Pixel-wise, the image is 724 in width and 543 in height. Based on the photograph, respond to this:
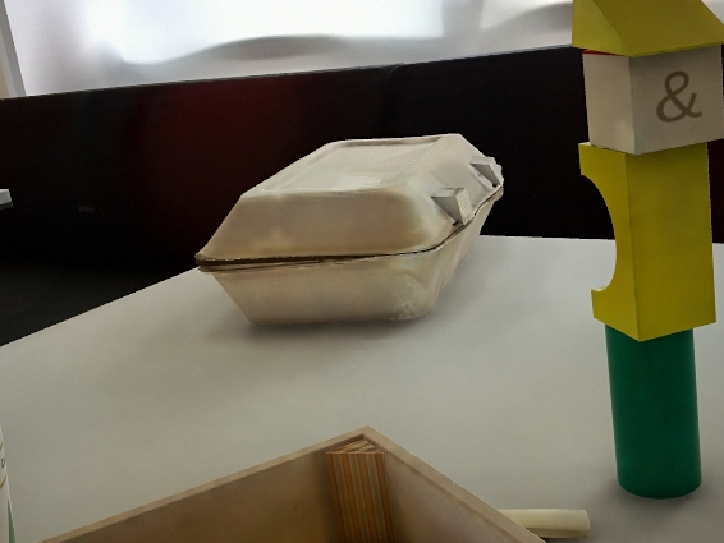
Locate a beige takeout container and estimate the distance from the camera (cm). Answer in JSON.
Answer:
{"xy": [288, 267], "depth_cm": 53.9}

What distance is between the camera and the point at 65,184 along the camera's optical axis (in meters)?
2.002

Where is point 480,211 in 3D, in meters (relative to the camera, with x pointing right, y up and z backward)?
(0.076, 0.038, -0.624)

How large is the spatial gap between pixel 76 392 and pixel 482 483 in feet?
0.818

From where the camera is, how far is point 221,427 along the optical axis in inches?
17.47

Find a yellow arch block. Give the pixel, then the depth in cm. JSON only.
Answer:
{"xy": [649, 191], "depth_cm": 29.8}

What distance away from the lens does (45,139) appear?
2027 millimetres

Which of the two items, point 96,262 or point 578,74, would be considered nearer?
point 578,74

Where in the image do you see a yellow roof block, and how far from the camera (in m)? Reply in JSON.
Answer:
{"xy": [658, 9], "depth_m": 0.280}

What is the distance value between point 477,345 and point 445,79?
919 mm

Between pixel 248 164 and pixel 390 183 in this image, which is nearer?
pixel 390 183

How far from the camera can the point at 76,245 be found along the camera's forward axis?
2011 millimetres

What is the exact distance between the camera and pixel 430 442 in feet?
1.307

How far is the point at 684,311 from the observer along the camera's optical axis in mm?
311

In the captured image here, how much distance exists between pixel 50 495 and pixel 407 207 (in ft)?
0.783

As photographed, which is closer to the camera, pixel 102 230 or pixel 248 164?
pixel 248 164

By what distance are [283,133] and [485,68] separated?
0.396 meters

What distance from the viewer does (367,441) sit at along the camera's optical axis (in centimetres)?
26.8

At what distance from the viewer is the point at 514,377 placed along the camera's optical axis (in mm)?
451

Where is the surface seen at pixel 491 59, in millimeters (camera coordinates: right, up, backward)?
(176, 288, -1322)
